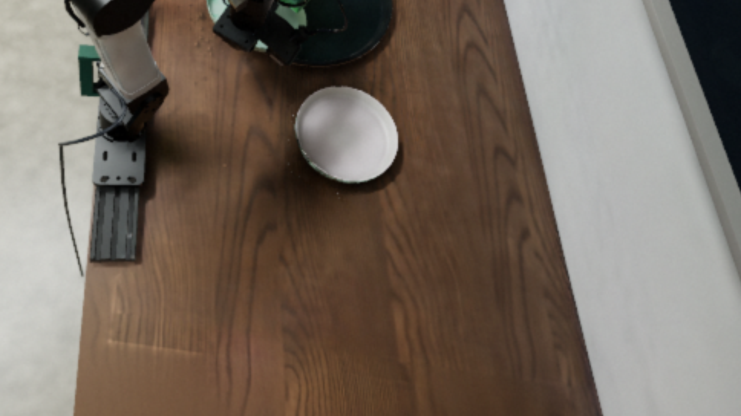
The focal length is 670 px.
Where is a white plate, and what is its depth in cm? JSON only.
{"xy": [328, 141], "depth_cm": 115.3}
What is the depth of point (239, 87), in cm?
115.3
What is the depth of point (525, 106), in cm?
136.6
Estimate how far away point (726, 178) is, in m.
0.93
